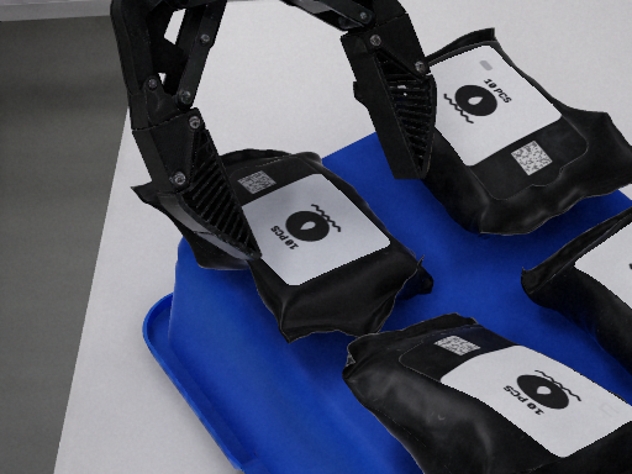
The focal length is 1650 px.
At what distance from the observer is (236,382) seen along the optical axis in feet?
2.560

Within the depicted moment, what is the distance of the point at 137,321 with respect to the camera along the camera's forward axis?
2.846 ft

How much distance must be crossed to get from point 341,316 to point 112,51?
1.622 m

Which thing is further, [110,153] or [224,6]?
[110,153]

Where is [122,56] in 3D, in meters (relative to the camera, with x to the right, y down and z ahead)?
(-0.081, -0.076, 0.694)

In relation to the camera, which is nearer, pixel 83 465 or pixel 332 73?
pixel 83 465

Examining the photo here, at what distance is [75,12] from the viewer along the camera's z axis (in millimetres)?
2065

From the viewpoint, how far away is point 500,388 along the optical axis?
2.137 feet

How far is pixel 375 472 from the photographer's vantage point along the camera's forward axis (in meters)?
0.688

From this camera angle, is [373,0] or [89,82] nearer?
[373,0]

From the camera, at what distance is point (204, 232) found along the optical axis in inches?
27.70

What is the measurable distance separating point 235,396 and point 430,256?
4.52 inches

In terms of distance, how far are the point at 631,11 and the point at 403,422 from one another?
0.454 metres

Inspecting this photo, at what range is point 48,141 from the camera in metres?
2.164

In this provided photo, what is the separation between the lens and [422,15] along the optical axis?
3.402ft

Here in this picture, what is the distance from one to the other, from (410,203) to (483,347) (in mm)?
132

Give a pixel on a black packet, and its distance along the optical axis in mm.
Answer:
(510, 174), 770 mm

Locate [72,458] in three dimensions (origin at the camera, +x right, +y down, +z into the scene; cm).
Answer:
(-11.9, 10.8, 80.5)
